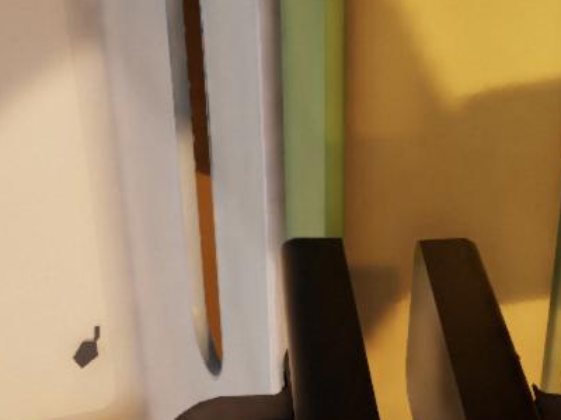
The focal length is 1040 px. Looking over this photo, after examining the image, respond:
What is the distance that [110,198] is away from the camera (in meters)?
0.330

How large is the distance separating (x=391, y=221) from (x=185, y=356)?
0.138m

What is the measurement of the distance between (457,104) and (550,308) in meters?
0.036

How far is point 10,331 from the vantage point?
343mm

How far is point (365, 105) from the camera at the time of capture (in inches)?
5.24

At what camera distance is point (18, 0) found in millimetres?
302

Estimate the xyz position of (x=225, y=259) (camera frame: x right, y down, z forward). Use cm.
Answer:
(-1.1, 1.0, 21.3)

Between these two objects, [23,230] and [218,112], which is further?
[23,230]

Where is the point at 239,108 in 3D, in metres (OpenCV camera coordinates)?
(-0.007, -0.018, 0.183)

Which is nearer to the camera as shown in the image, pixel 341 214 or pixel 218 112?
pixel 341 214

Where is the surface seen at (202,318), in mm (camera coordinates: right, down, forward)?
(-19, 27, 253)

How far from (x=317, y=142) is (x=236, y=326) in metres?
0.084

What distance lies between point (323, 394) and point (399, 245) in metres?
0.052

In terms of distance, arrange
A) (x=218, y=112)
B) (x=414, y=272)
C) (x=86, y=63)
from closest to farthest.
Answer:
(x=414, y=272) → (x=218, y=112) → (x=86, y=63)

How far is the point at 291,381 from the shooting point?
0.326 feet

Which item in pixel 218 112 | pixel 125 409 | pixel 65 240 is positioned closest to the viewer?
pixel 218 112

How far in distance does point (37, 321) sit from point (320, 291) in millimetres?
252

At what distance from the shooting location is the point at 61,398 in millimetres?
357

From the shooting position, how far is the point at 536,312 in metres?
0.151

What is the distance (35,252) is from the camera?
0.334m

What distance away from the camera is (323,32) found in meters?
0.127

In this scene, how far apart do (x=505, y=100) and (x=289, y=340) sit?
5.1 cm
